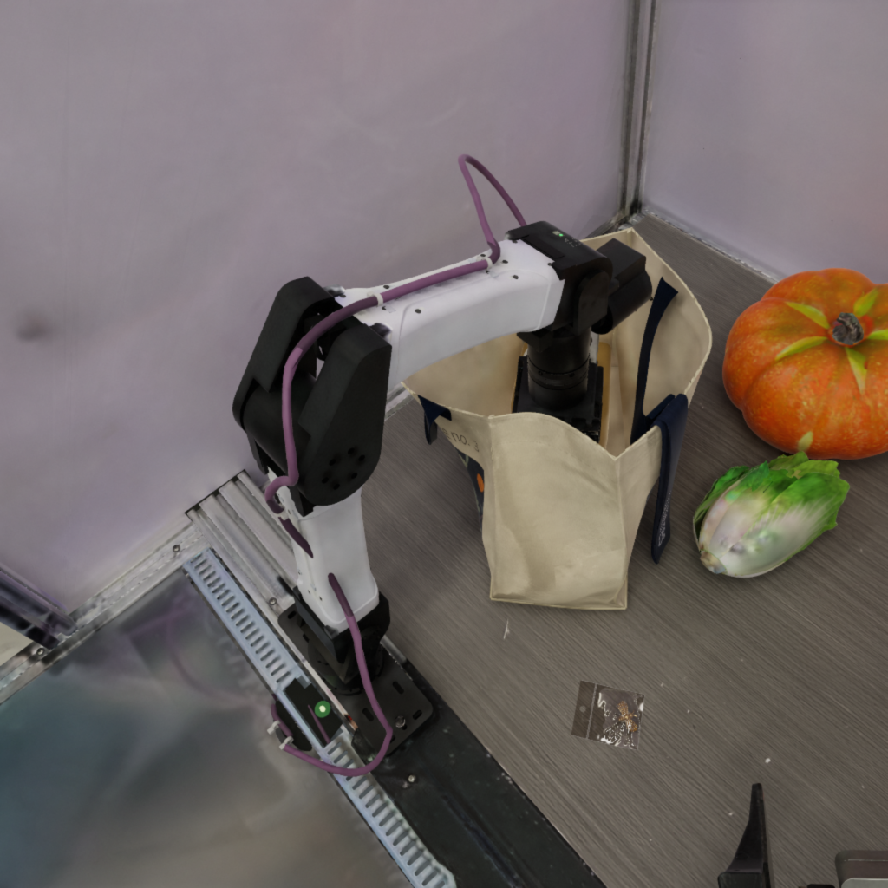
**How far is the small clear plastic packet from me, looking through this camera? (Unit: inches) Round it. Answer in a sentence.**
The camera is separated from the small clear plastic packet by 30 inches.

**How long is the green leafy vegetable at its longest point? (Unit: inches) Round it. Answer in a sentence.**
The longest measurement of the green leafy vegetable is around 7 inches.

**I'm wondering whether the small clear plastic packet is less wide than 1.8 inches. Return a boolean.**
false

